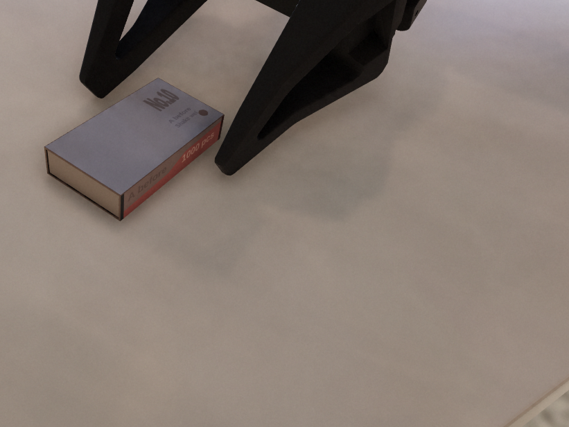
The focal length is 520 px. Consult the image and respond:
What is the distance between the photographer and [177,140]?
6.45 inches

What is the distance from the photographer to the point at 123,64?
0.19 meters

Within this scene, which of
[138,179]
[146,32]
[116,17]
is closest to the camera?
[138,179]

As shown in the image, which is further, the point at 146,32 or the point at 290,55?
the point at 146,32

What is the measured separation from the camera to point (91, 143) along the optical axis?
6.06 inches

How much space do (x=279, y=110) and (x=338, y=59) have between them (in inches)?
1.25

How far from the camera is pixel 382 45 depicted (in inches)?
7.27

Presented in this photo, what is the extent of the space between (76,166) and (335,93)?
0.09 m

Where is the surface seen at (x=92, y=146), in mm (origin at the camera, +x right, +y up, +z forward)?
(-57, 20, 153)

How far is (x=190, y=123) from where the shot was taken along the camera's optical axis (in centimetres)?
17.1

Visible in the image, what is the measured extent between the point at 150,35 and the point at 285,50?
0.224 feet

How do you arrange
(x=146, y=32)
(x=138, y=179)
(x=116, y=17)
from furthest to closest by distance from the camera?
(x=146, y=32) > (x=116, y=17) > (x=138, y=179)

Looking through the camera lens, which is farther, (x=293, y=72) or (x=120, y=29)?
(x=120, y=29)

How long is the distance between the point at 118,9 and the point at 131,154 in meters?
0.05

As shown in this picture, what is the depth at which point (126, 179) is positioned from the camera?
148mm

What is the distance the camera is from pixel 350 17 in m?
0.15

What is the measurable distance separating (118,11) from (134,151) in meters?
0.05

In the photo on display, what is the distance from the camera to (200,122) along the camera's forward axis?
0.566ft

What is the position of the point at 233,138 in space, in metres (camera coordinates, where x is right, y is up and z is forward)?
(-0.016, 0.023, 0.160)

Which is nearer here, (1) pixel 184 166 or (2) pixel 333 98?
(1) pixel 184 166

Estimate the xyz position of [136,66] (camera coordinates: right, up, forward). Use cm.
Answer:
(-5.6, 5.6, 19.4)

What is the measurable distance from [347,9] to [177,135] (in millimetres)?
64

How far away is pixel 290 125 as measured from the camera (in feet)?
0.61
